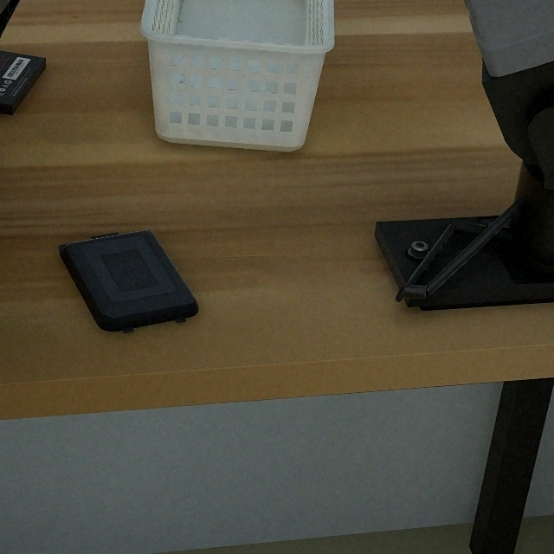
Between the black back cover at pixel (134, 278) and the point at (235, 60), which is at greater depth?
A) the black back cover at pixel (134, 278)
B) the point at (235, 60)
B)
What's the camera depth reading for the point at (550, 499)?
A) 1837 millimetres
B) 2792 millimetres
A)
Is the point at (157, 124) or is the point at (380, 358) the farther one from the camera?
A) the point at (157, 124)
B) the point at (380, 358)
A)
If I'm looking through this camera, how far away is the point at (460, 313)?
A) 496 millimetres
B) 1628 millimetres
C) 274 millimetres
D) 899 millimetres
D)
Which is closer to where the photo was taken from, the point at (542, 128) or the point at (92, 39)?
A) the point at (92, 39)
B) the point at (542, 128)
B)
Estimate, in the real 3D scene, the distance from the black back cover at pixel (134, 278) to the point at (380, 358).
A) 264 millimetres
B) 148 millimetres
B)
